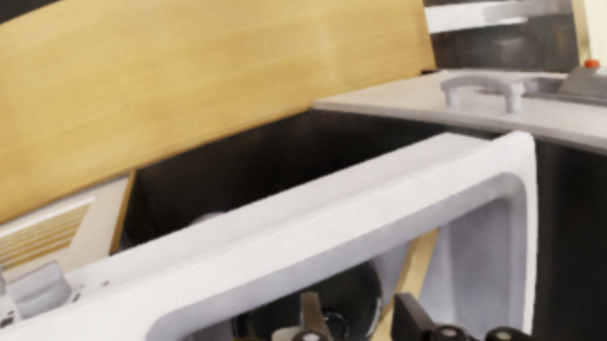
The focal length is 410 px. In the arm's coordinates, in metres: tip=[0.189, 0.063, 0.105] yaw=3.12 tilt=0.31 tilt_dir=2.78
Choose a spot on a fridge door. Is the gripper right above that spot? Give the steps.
Fridge door: pixel (531, 105)
Where the gripper would land: (317, 275)
Gap right in the image ≈ 0.225 m
Gap up in the image ≈ 0.095 m
Image right, in the arm's axes = (cos(yaw), sin(yaw)) = (cos(3.12), sin(3.12)) = (-1.000, 0.022)
Image up, in the arm's axes = (-sin(yaw), cos(yaw)) = (-0.022, -1.000)
Move = gap right × image right + gap up × image up = 0.225 × (-1.000, 0.022) + 0.095 × (-0.022, -1.000) = (-0.227, -0.090) m
Target = tip + move = (0.189, 0.063) + (-0.227, -0.090) = (-0.038, -0.027) m
Distance to move = √((-0.227)² + (-0.090)²) = 0.244 m
Lined up (within 0.02 m)? 0.244 ≥ 0.02, so no
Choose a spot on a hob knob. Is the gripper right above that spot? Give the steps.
Hob knob: pixel (36, 295)
Where the gripper would land: (317, 275)
Gap right in the image ≈ -0.157 m
Gap up in the image ≈ -0.022 m
Image right, in the arm's axes = (cos(yaw), sin(yaw)) = (cos(3.12), sin(3.12)) = (-1.000, 0.022)
Image up, in the arm's axes = (-sin(yaw), cos(yaw)) = (-0.022, -1.000)
Move = gap right × image right + gap up × image up = -0.157 × (-1.000, 0.022) + (-0.022) × (-0.022, -1.000) = (0.157, 0.019) m
Target = tip + move = (0.189, 0.063) + (0.157, 0.019) = (0.346, 0.082) m
Distance to move = √(0.157² + 0.019²) = 0.158 m
Lined up (within 0.02 m)? 0.158 ≥ 0.02, so no
